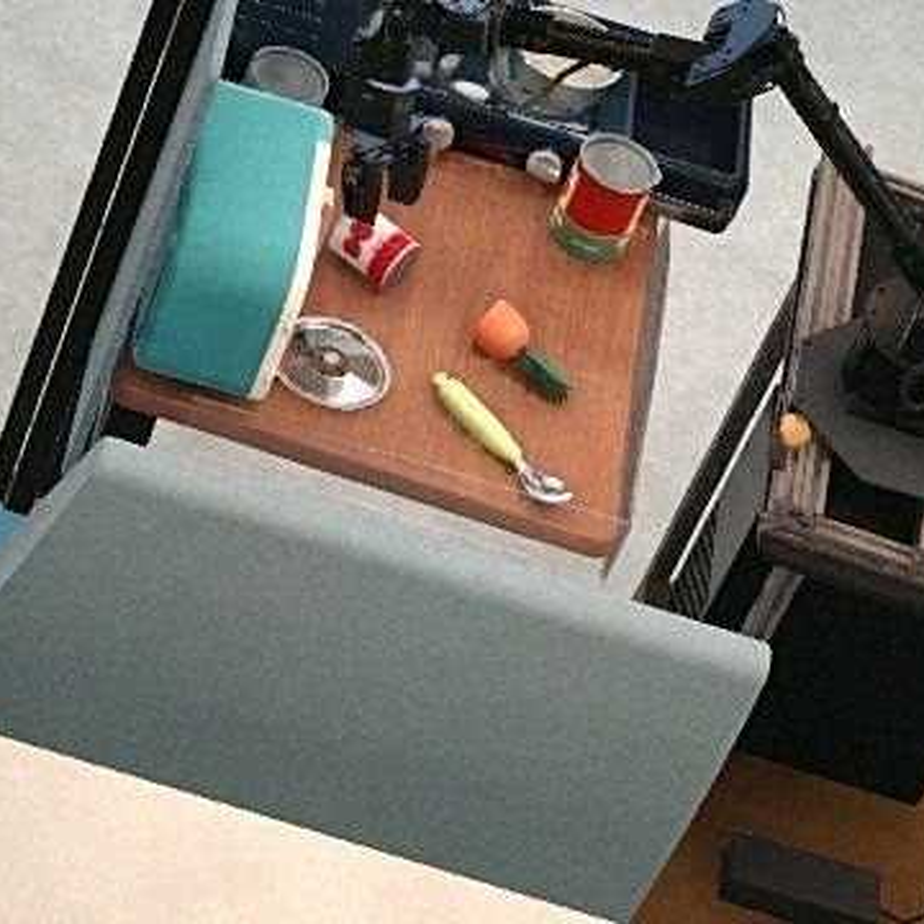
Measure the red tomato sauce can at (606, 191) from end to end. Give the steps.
Actual span ≈ 10.4 cm
Opposite edges: (574, 256), (631, 141)
Apparent span = √((631 - 574)² + (256 - 141)²) = 128 px
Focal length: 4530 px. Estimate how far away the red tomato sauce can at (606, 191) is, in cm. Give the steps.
Depth = focal length × actual span / apparent span = 4530 × 10.4 / 128 = 368.1 cm
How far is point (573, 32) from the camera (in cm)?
346.2
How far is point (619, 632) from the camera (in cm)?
327.5
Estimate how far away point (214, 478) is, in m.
3.242
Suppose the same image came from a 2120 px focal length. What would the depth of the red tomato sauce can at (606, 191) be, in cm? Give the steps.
Depth = focal length × actual span / apparent span = 2120 × 10.4 / 128 = 172.2 cm
